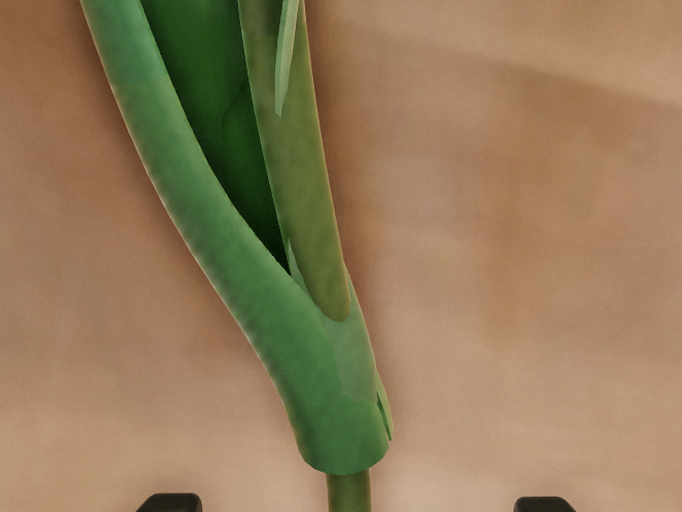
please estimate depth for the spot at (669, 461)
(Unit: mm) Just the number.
116
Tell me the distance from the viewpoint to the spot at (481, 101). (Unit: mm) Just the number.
92
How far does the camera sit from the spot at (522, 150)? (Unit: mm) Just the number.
95
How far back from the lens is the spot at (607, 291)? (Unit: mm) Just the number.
104
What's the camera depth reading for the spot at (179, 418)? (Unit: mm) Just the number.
113
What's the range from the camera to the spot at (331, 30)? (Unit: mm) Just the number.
89
